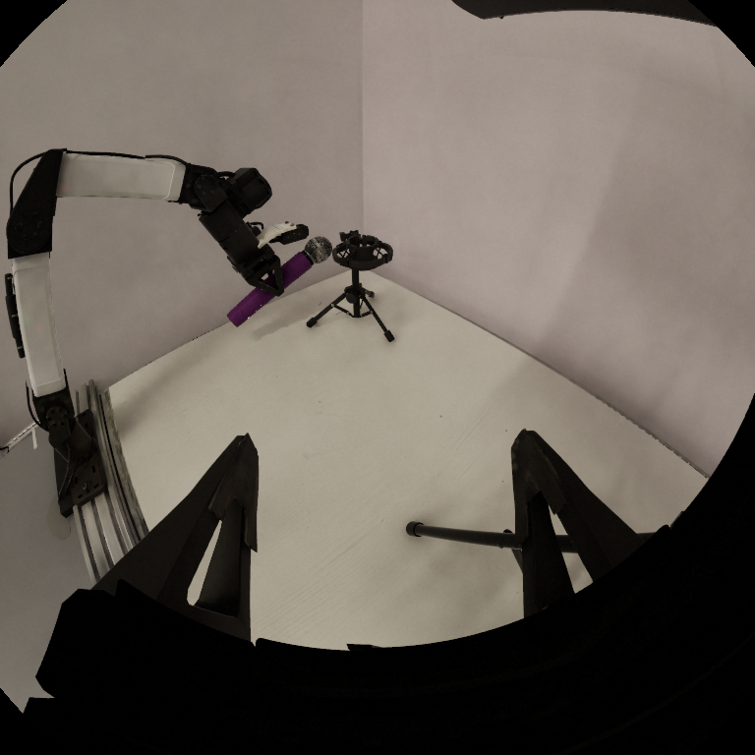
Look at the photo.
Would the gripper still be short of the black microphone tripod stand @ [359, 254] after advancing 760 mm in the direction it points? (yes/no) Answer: No.
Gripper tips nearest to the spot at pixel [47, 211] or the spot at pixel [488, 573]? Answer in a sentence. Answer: Of the spot at pixel [47, 211] and the spot at pixel [488, 573], the one the claw is nearest to is the spot at pixel [488, 573].
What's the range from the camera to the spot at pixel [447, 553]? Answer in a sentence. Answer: The photo places the spot at pixel [447, 553] at a depth of 356 mm.
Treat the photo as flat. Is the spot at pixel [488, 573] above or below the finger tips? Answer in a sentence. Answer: The spot at pixel [488, 573] appears below the finger tips in the photo.
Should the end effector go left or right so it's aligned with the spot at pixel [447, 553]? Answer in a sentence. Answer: Relative to the end effector, the spot at pixel [447, 553] falls on the right.
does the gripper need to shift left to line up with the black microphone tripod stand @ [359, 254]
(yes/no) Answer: Yes.
